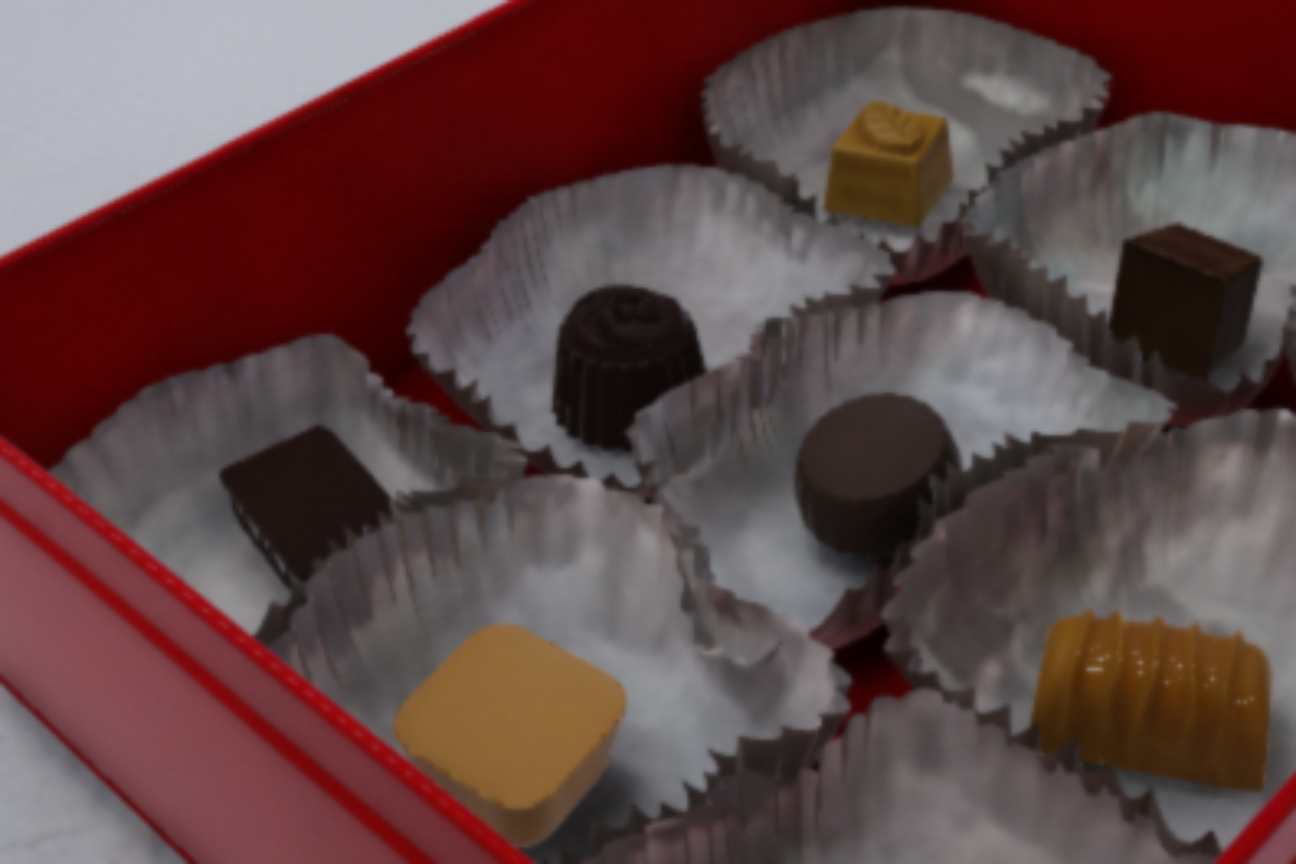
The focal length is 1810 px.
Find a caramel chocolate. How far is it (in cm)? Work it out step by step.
Pixel: (1111, 666)
Opposite edges: (1037, 674), (1269, 716)
Size in pixels = sqrt((1269 - 1037)**2 + (716 - 674)**2) = 236 px
Real size ~ 3.1 cm
Depth = focal length * real size / size in pixels = 1810 * 3.1 / 236 = 23.8 cm
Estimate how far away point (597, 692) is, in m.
0.257
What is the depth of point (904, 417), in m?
0.295
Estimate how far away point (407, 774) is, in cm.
18.7
